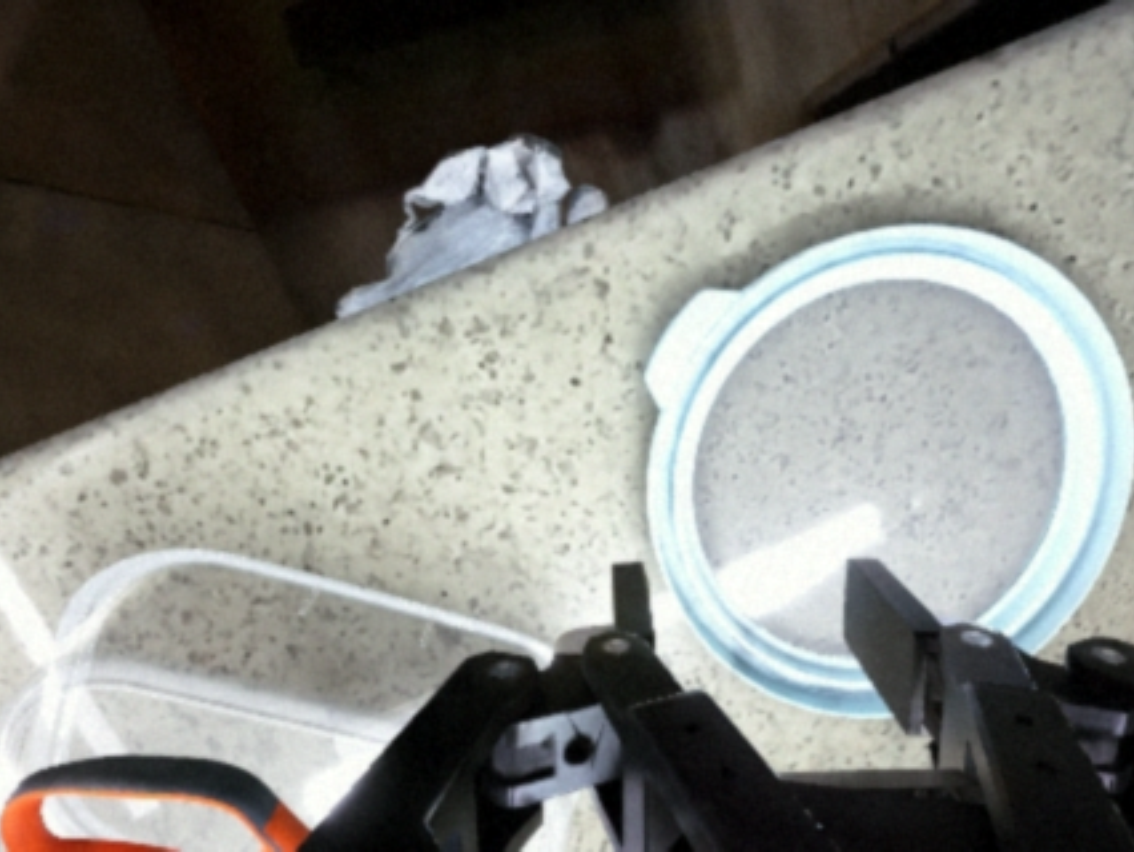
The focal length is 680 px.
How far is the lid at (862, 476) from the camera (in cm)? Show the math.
Actual span ≈ 19.0 cm
Edge pixels: (658, 555), (1125, 375)
Span in pixels = √((1125 - 658)² + (555 - 375)²) = 500 px
Distance from the camera = focal length × actual span / span in pixels = 680 × 19.0 / 500 = 25.8 cm
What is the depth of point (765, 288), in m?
0.241
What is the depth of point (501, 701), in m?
0.101
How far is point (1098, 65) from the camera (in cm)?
24.6
